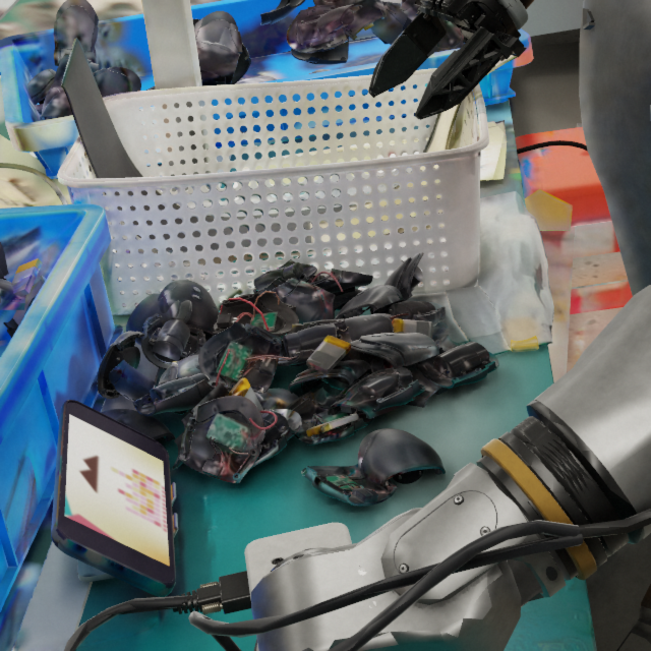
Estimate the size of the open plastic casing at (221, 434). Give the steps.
True size ~ 5.4 cm
Edges: (190, 418), (259, 454)
Size in pixels = sqrt((259 - 190)**2 + (454 - 418)**2) = 78 px
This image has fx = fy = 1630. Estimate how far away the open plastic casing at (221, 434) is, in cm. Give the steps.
Distance = focal length * true size / size in pixels = 1630 * 5.4 / 78 = 112.8 cm
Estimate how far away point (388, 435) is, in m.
1.09
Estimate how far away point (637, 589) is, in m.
1.15
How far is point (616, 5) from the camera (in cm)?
86.2
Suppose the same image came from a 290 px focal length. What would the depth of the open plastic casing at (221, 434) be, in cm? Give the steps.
Distance = focal length * true size / size in pixels = 290 * 5.4 / 78 = 20.1 cm
